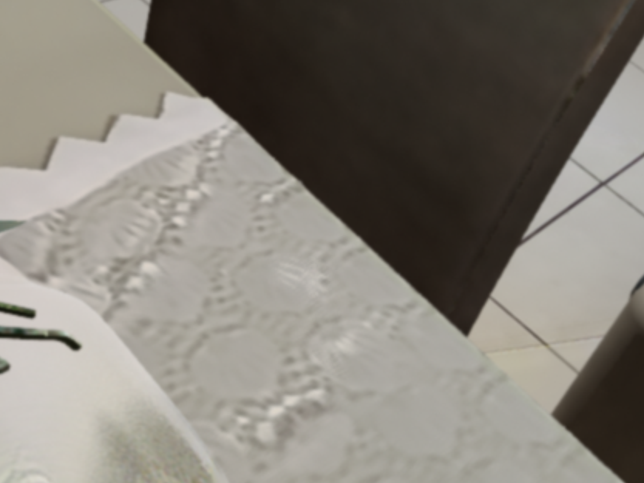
So which is further, the point at column 553, row 469 or the point at column 522, row 227?
the point at column 522, row 227
How far into the scene is the point at column 172, row 204, counting from the camera in inches?
22.0 inches
Estimate how far the point at column 345, row 295 lies from the point at column 365, row 442 in the physical scene. (in inches)
3.9 inches
The point at column 166, row 324 to the point at column 522, row 227, how far in inches?
14.3 inches
What is the direct line distance between the point at column 553, row 469 and the point at column 172, row 204 in inches?
10.7 inches
Estimate how far from the lens the point at column 345, row 295 is. (in inches)
21.1 inches
Along the viewing direction, how far away is the point at column 166, row 324 in inches?
19.6 inches
Is the point at column 365, row 442 nearer to the camera than the point at column 183, row 207, or the other way round?
the point at column 365, row 442
